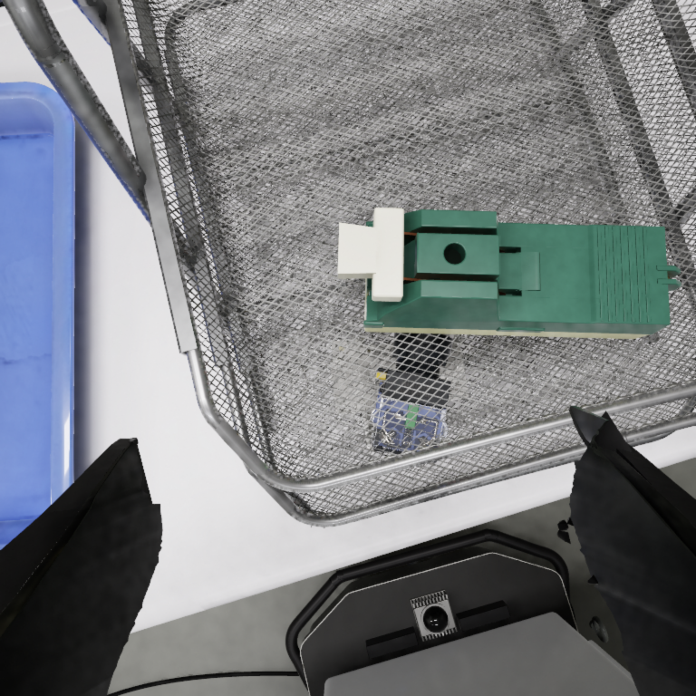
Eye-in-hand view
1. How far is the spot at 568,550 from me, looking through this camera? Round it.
Maybe 109 centimeters.
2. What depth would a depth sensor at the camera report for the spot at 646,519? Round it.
The depth is 8 centimeters.
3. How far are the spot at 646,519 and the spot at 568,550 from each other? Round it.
They're about 115 centimeters apart.
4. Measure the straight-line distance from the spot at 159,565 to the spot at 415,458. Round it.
Looks like 23 centimeters.
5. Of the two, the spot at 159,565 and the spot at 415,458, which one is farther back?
The spot at 159,565 is more distant.
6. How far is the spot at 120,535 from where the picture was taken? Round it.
It's 9 centimeters away.
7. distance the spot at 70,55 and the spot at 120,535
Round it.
About 14 centimeters apart.
